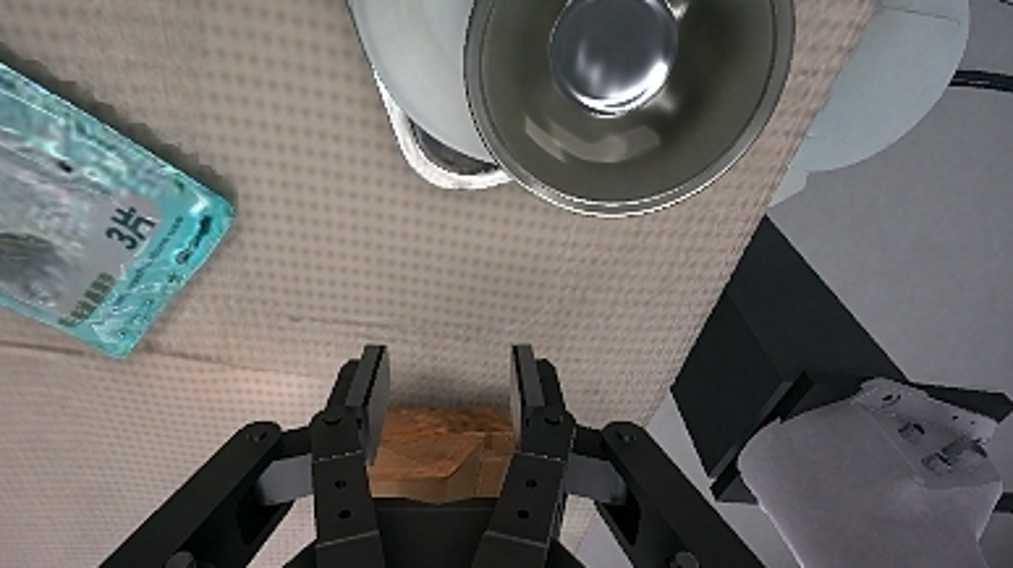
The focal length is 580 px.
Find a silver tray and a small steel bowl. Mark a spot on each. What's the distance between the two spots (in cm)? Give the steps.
Silver tray: pixel (425, 147), depth ≈ 31.6 cm
Small steel bowl: pixel (671, 66), depth ≈ 29.3 cm
Difference in the image plane ≈ 13.0 cm
Depth difference = 31.6 - 29.3 = 2.3 cm
Straight-line distance = √(difference in the image plane² + depth difference²) = √(13.0² + 2.3²) = 13.2 cm
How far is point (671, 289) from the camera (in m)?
0.414
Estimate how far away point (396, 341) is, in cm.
43.0
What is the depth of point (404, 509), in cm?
12.9
